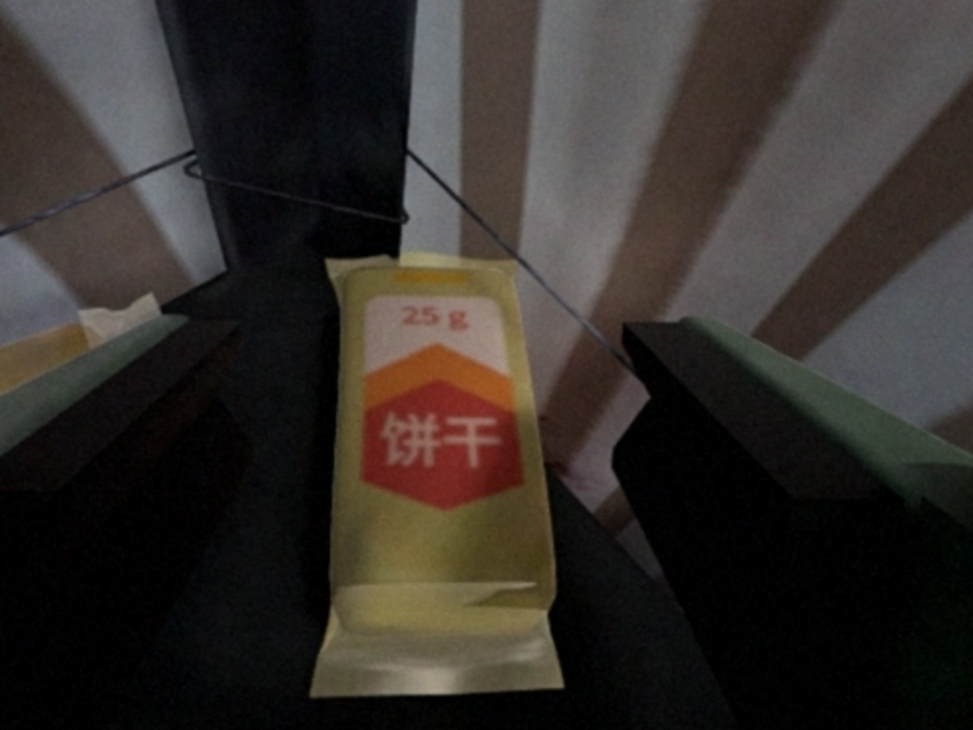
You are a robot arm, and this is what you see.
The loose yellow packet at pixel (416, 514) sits 12.0 cm from the camera.
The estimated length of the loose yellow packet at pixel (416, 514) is 8.9 cm.
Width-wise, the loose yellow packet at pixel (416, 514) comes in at 3.6 cm.
